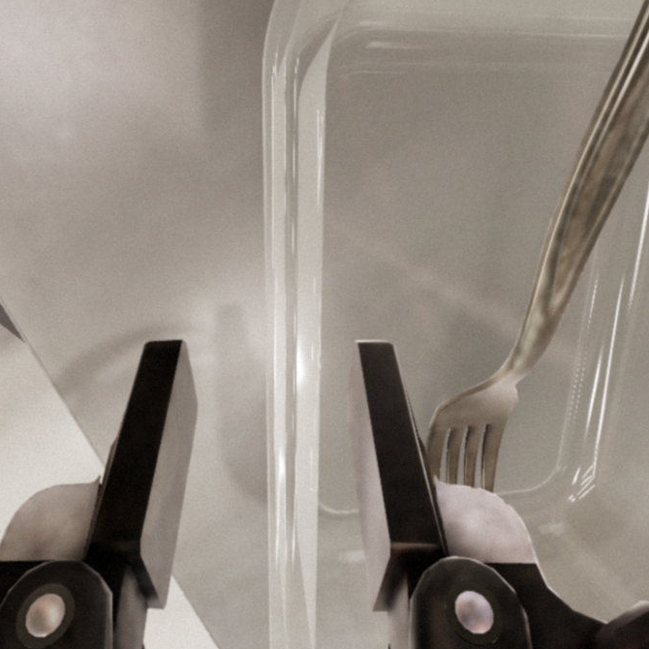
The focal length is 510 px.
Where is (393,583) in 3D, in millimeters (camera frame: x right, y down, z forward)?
(9, 34, 71)

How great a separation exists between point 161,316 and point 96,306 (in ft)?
0.056

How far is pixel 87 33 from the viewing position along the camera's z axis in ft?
0.363

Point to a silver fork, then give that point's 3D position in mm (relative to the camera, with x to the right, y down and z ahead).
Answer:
[492, 401], at (48, 22, 154)

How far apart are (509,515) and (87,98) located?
0.122 metres

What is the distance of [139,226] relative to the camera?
12.8 cm

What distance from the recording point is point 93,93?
115 mm

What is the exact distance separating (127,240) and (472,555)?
0.347 ft

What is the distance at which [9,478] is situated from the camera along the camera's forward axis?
3.400 ft

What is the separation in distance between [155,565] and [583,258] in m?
0.102

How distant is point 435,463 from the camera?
16.6cm

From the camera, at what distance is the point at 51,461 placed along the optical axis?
104.7 centimetres

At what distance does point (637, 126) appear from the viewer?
3.78 inches

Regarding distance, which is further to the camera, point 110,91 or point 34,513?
point 110,91

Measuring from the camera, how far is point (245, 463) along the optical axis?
159 mm

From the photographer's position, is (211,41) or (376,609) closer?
(376,609)

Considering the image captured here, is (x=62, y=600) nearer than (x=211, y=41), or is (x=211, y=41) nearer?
(x=62, y=600)

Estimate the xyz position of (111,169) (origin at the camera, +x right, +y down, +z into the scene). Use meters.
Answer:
(-0.053, -0.039, 0.122)
